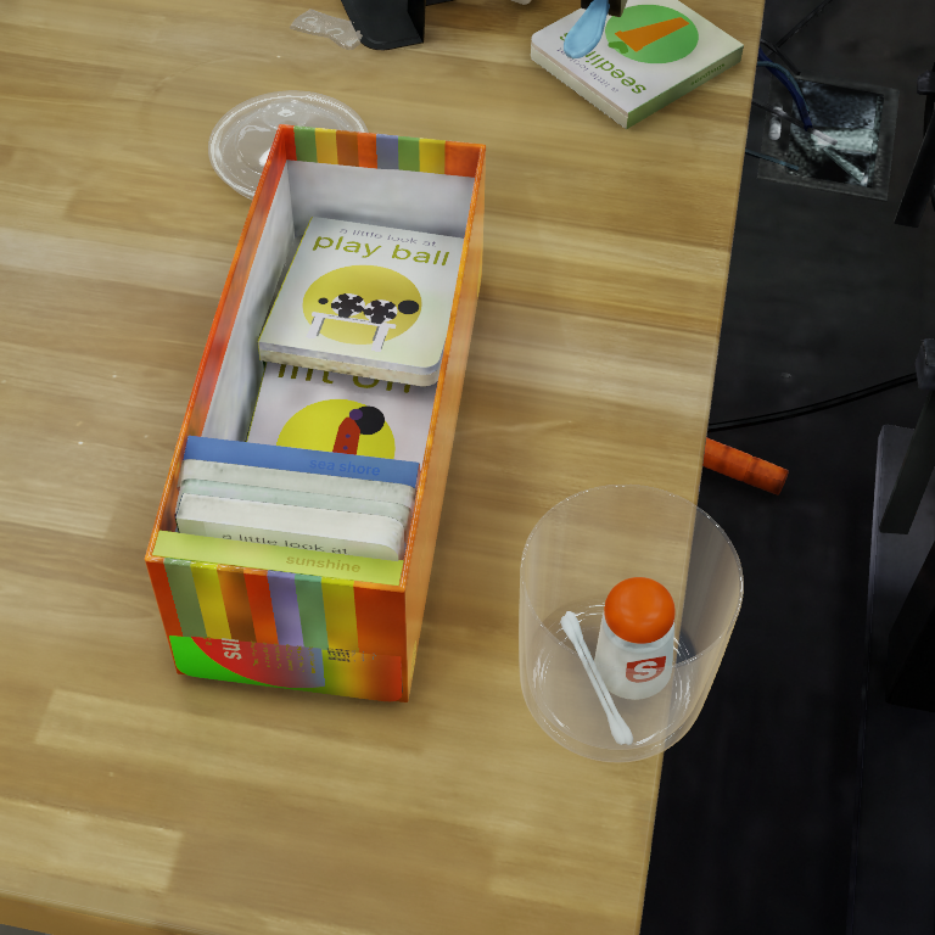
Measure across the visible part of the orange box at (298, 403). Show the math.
Real span: about 12.5 cm
Endpoints: (193, 385), (455, 430)
Apparent span = sqrt((455 - 193)^2 + (430 - 385)^2) = 266 px
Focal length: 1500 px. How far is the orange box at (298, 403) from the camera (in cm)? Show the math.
Depth = focal length * real span / apparent span = 1500 * 12.5 / 266 = 70.5 cm
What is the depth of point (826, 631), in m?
1.551
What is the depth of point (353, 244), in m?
0.789
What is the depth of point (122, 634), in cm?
68.8
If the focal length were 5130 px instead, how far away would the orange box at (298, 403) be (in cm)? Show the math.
Depth = focal length * real span / apparent span = 5130 * 12.5 / 266 = 241.1 cm
